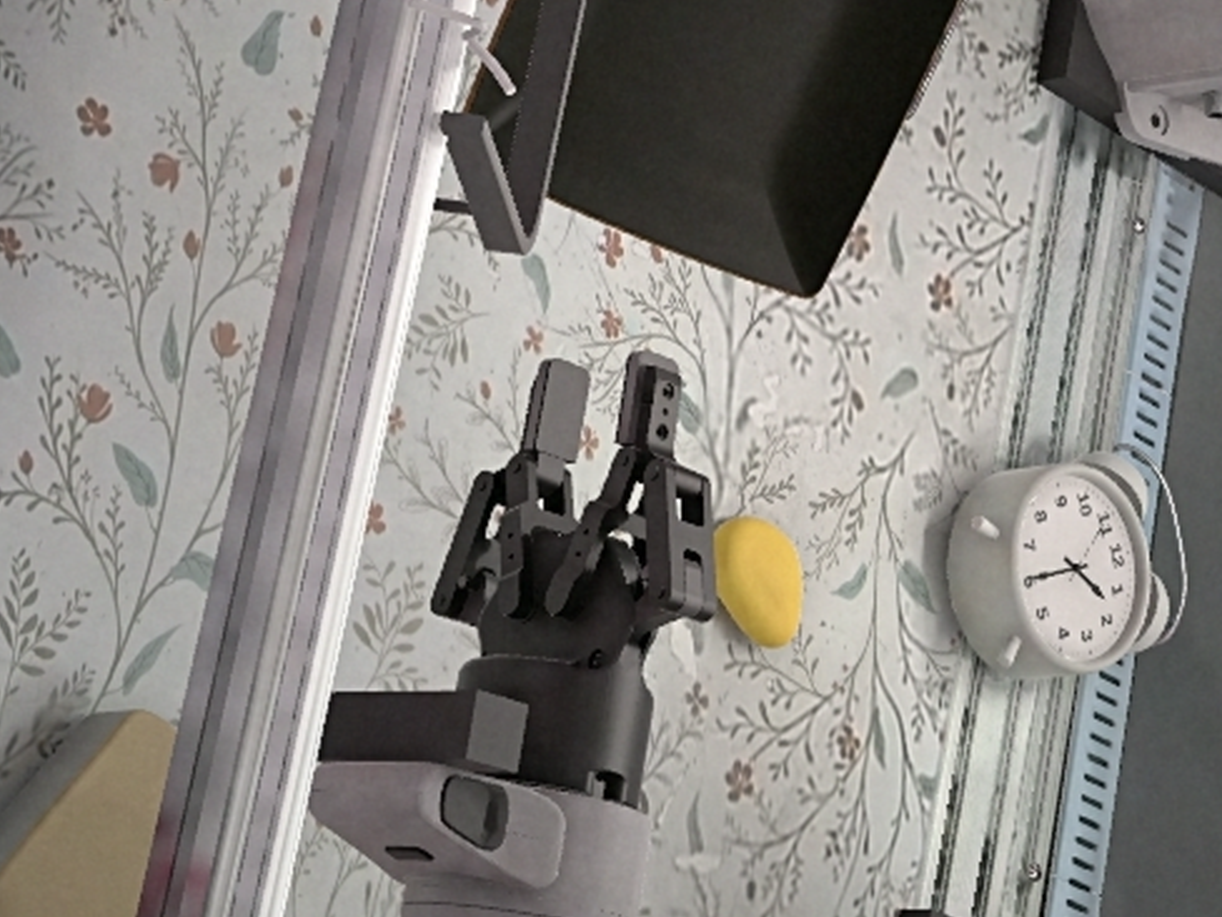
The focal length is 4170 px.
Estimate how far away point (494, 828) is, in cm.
150.4
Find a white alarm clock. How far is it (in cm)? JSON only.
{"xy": [1055, 590], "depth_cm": 206.0}
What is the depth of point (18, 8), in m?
1.675
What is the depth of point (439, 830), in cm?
148.9
